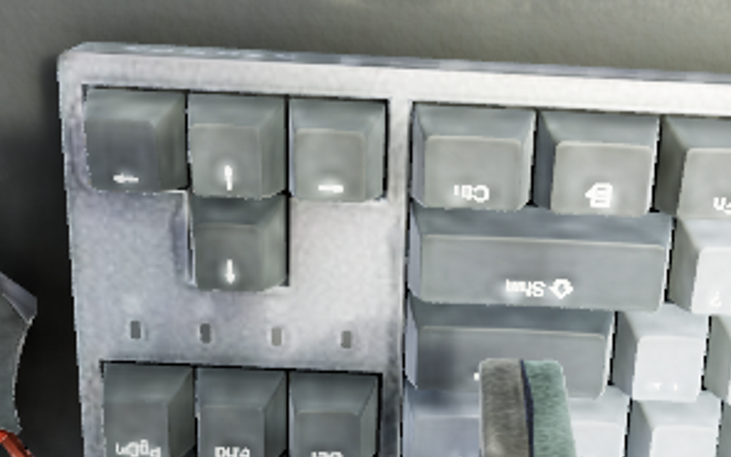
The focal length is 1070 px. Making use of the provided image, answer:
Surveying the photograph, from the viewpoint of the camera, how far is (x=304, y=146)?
0.646 ft

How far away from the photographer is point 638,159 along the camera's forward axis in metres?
0.192

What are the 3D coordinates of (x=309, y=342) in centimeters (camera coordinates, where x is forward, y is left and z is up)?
(22.0, 1.1, -2.3)

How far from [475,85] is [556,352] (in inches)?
2.13

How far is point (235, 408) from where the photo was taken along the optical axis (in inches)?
8.49

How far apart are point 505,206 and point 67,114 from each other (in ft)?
0.279

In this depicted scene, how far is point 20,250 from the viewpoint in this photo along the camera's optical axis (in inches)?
9.54

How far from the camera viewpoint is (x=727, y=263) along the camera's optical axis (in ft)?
0.646

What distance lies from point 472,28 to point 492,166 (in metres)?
0.034

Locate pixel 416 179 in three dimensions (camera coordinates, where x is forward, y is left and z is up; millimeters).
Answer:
(203, -10, 9)

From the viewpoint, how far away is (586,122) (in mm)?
197

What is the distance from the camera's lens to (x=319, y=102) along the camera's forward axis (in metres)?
0.203

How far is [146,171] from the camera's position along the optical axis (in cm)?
20.2

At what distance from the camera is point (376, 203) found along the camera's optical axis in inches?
8.24

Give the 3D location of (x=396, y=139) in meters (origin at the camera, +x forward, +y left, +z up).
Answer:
(0.205, -0.006, 0.017)
